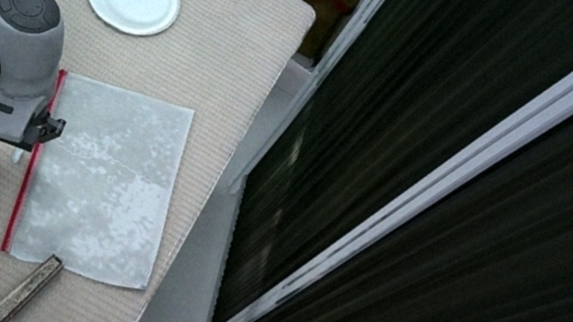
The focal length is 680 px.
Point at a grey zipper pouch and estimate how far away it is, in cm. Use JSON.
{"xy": [105, 185], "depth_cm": 110.4}
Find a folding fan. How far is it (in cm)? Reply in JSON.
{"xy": [48, 270], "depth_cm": 100.1}
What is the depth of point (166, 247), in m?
1.103
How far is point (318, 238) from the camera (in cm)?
118.2
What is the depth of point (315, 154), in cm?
134.2
